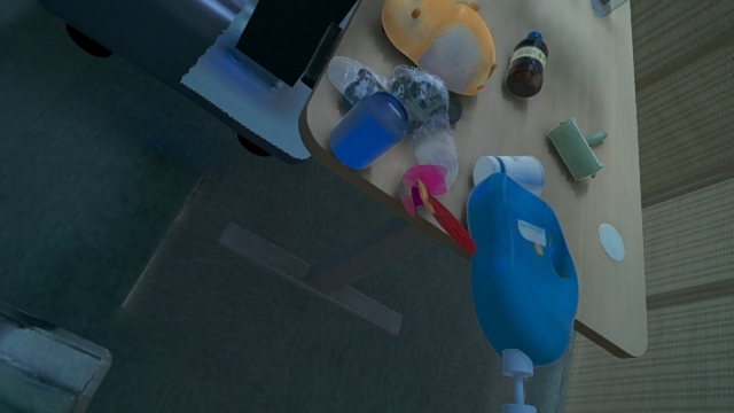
I want to know how far the surface at column 663, row 88 is from the camera. Answer in a sentence.
Answer: Seen from the camera, the surface at column 663, row 88 lies at a depth of 1893 mm.
What's the z-distance of the blue plastic detergent jug at column 517, row 236 from the camera? Answer in a sentence.
Answer: In this image, the depth of the blue plastic detergent jug at column 517, row 236 is roughly 584 mm.
I'm trying to figure out if the yellow plush toy at column 462, row 62 or the green lint roller at column 562, row 134 is closer to the camera. Which? Answer in a sentence.
Answer: Comparing the yellow plush toy at column 462, row 62 with the green lint roller at column 562, row 134, the nearer to the camera is the yellow plush toy.
Between the surface at column 457, row 77 and the blue cylindrical container at column 362, row 149, what's closest to the camera? Answer in a sentence.
Answer: When the surface at column 457, row 77 and the blue cylindrical container at column 362, row 149 are compared by distance to the camera, the closer is the blue cylindrical container at column 362, row 149.
Check whether the distance from the camera to the dark cola bottle at column 529, row 71 is below 600 mm. (Y/N)
Answer: N
hey which is further back, the surface at column 502, row 134 or the surface at column 418, row 44
Answer in a sentence.
Answer: Between the surface at column 418, row 44 and the surface at column 502, row 134, the one that lies farther from the camera is the surface at column 502, row 134.
What's the straight distance from the green lint roller at column 562, row 134 over to the blue cylindrical container at column 362, row 149? Answer in a sentence.
Answer: The straight-line distance between the green lint roller at column 562, row 134 and the blue cylindrical container at column 362, row 149 is 456 mm.
